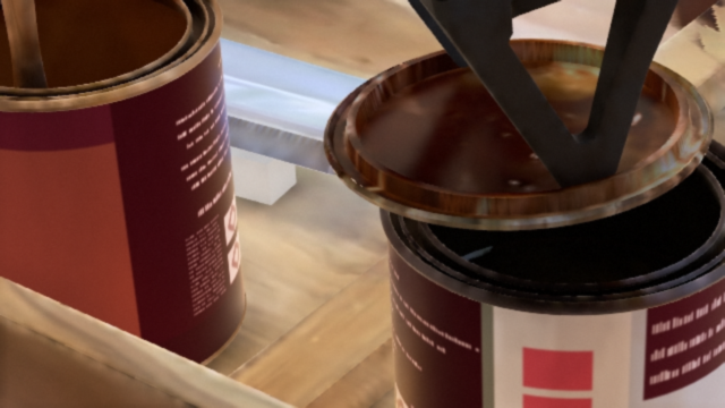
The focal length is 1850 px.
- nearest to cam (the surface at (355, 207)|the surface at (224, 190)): The surface at (224, 190)
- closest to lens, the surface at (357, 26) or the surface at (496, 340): The surface at (496, 340)
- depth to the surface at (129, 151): 61.5 centimeters
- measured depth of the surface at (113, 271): 63.5 centimeters
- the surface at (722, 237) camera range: 52.0 centimeters
